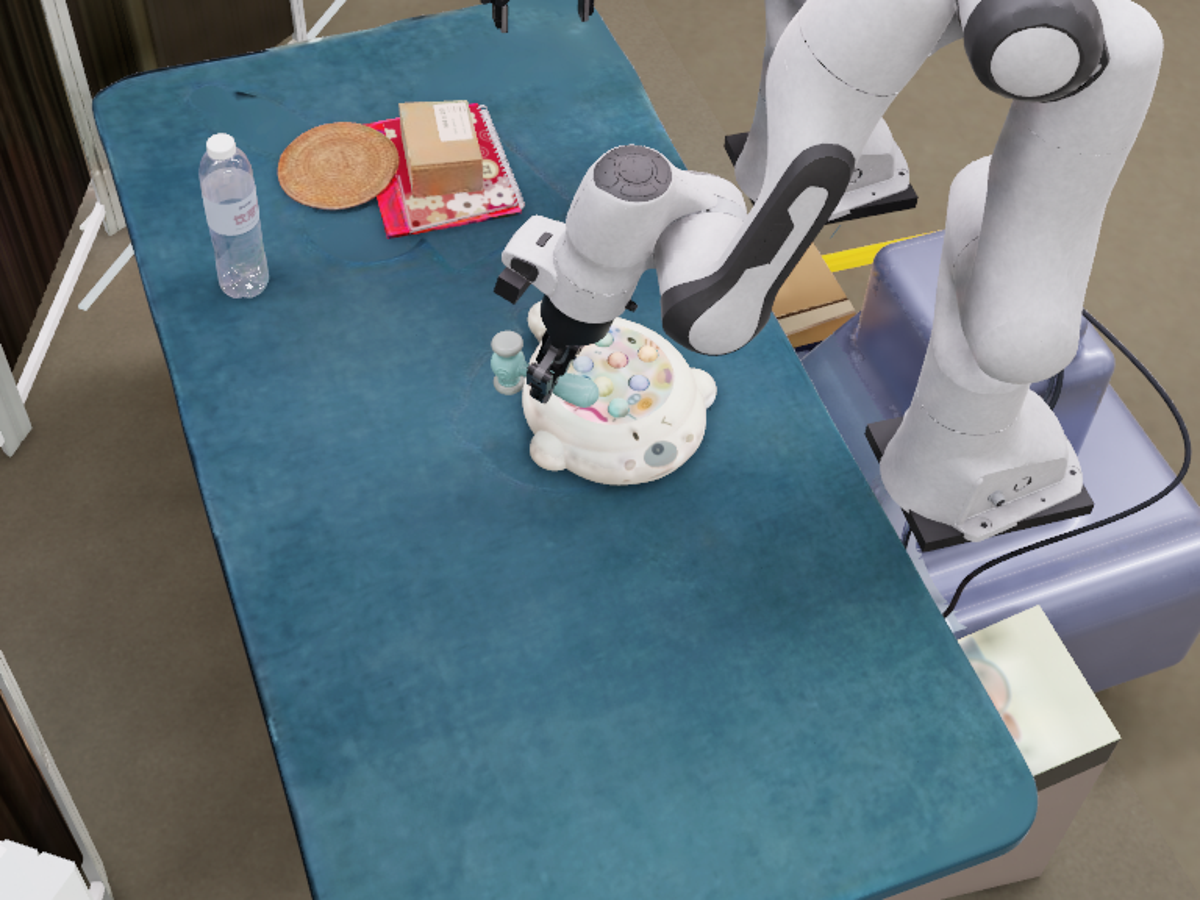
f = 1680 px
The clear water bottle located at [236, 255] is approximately 0.06 metres in width.
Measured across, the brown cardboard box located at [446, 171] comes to 0.09 metres.
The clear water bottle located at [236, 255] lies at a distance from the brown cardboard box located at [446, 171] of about 0.29 metres.
